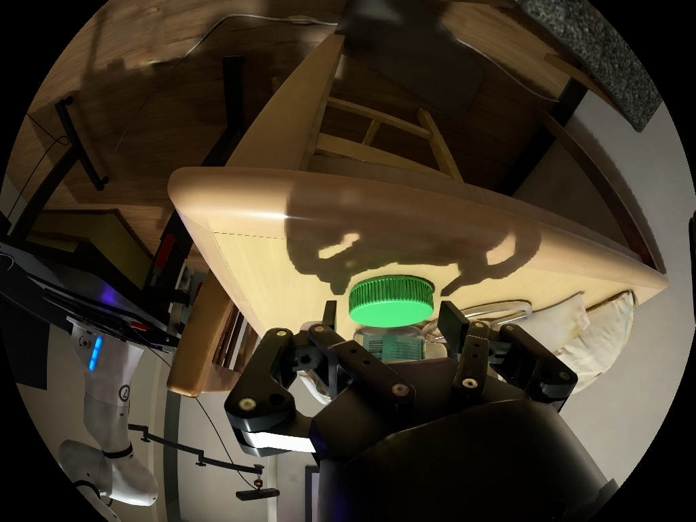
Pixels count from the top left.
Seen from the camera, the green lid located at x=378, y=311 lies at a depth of 0.156 meters.
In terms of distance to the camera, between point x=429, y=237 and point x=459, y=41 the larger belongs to point x=459, y=41.
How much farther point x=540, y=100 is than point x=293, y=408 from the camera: 0.511 meters.
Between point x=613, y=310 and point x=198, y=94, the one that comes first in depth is point x=613, y=310.
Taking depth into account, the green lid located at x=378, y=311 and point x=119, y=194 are 1.752 meters apart.
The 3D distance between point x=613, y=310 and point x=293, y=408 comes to 0.420 meters.
